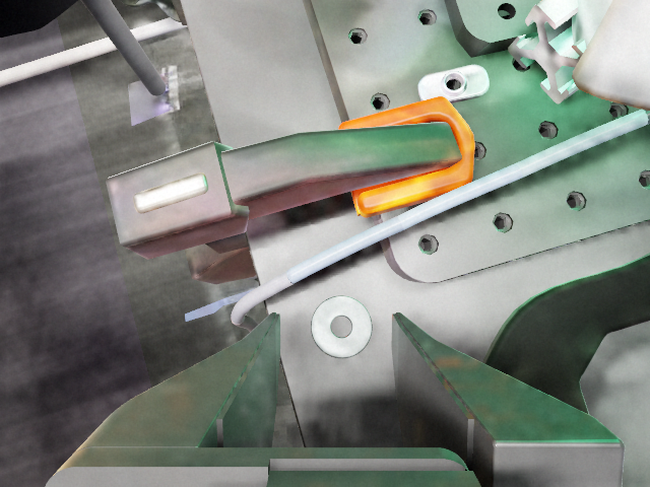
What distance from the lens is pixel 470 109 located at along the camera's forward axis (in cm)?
16.4

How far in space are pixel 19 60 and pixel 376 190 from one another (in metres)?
1.246

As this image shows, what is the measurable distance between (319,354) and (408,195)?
60 millimetres

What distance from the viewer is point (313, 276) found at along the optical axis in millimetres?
166

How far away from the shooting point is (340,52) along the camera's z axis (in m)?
0.168

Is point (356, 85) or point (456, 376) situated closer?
point (456, 376)

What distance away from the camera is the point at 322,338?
160 mm

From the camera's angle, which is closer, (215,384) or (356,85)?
(215,384)

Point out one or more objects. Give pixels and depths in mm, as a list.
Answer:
- washer (361, 319): 161 mm
- small metal fastener (478, 80): 163 mm
- clamp (374, 158): 136 mm

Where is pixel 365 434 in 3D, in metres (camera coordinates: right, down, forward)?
(0.013, 0.062, 0.158)

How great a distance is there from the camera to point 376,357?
0.162 metres

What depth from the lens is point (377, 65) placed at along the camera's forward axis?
167mm

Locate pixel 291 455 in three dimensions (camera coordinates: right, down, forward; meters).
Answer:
(-0.005, 0.031, 0.070)

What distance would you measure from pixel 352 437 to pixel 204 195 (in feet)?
0.299

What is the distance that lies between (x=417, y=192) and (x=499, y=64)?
58 millimetres

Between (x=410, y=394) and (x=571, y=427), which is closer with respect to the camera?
(x=571, y=427)

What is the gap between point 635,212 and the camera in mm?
158

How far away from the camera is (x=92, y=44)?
1.063 m
